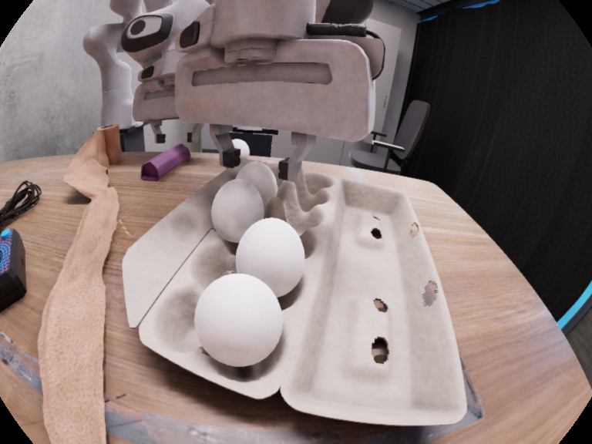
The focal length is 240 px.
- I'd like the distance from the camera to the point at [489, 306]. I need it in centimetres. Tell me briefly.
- Close to 18.4 centimeters.
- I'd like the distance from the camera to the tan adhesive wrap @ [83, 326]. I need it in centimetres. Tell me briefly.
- Close to 11.1 centimeters.
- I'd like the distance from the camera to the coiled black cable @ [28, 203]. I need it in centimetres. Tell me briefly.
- Close to 19.5 centimeters.
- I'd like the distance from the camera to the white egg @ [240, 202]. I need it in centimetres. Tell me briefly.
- Close to 17.1 centimeters.
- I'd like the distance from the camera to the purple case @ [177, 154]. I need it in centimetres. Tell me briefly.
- Close to 37.3 centimeters.
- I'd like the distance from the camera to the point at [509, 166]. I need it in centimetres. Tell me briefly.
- Close to 110.5 centimeters.
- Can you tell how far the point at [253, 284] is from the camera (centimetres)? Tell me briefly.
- It's roughly 9.8 centimeters from the lens.
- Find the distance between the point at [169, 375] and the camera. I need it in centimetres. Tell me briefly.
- Roughly 11.1 centimeters from the viewpoint.
